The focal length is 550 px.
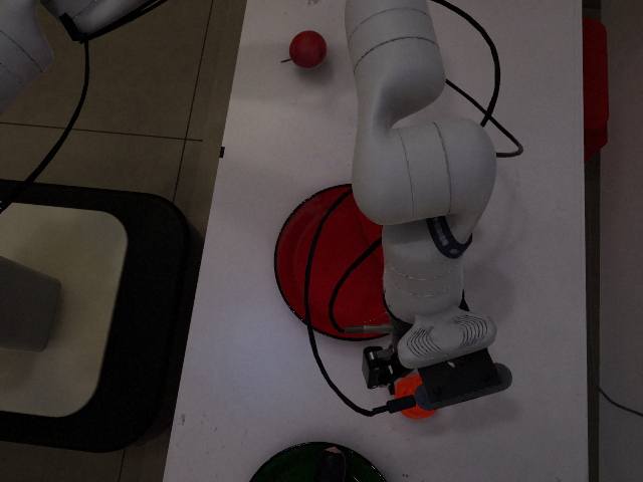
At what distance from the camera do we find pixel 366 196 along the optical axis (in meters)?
0.387

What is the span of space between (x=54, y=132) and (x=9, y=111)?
15.6 centimetres

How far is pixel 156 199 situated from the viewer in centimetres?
122.8

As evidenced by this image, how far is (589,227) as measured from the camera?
4.642 feet

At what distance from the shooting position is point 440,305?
0.492 meters

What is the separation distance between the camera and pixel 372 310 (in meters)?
0.834

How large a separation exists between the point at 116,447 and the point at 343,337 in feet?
1.960

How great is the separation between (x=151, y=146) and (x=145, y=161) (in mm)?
47

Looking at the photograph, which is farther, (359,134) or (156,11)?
(156,11)

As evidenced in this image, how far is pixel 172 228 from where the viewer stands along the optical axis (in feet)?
3.963

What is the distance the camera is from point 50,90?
158.9 cm

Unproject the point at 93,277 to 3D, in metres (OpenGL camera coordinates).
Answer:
(-0.488, -0.079, -1.172)

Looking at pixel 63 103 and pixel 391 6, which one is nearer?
pixel 391 6

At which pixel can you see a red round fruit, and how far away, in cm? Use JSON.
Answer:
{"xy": [308, 48], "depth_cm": 90.1}

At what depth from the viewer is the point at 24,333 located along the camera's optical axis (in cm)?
104.9

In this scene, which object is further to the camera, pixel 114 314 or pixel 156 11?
pixel 156 11

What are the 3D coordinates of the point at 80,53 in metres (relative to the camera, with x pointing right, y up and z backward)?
(-0.713, 0.555, -1.619)

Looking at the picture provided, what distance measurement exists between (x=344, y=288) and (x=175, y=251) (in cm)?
50.0
